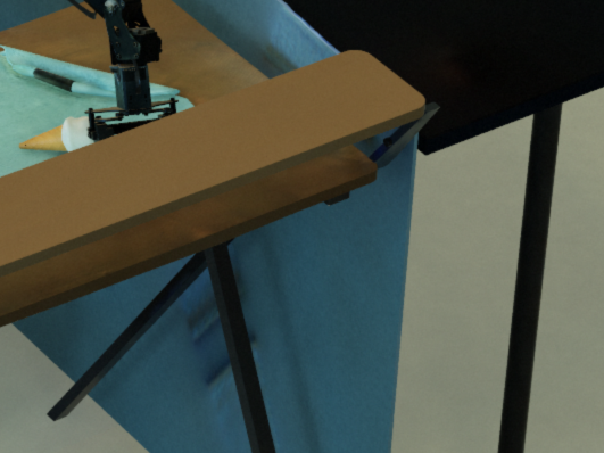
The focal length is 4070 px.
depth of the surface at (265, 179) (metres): 4.4
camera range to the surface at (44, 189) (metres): 4.1
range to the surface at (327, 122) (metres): 4.2
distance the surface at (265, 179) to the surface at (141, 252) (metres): 0.2
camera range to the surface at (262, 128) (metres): 4.2
